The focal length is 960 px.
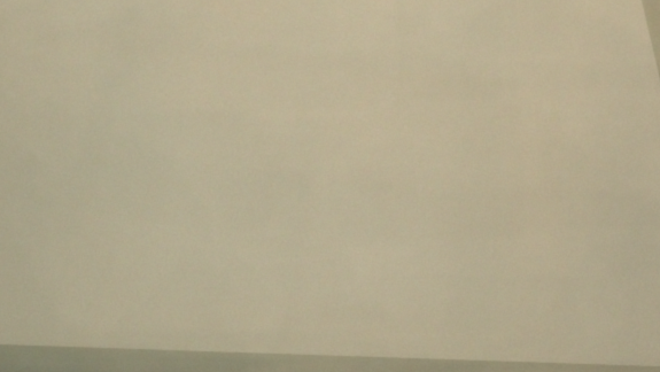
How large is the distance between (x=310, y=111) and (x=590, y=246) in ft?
0.089

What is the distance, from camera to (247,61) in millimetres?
90

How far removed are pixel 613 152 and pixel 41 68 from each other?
0.172ft

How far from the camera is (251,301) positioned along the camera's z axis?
0.249 feet

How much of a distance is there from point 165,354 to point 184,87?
0.026 m

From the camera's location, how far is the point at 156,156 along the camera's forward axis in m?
0.083

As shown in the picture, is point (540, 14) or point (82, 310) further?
point (540, 14)

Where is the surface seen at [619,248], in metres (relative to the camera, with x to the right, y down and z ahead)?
(0.024, 0.005, 0.080)

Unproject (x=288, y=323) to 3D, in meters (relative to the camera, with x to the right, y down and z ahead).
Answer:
(-0.003, 0.011, 0.075)

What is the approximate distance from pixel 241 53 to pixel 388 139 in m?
0.017

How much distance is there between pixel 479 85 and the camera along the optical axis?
0.293 feet

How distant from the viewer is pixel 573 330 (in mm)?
76

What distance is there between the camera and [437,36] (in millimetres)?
93

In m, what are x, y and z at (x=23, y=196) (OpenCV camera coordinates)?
(-0.026, 0.001, 0.080)

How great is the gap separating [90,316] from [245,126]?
0.071 feet

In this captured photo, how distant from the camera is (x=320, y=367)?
0.073 metres

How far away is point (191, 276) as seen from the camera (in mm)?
77

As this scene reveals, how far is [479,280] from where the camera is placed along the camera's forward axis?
7.8 cm
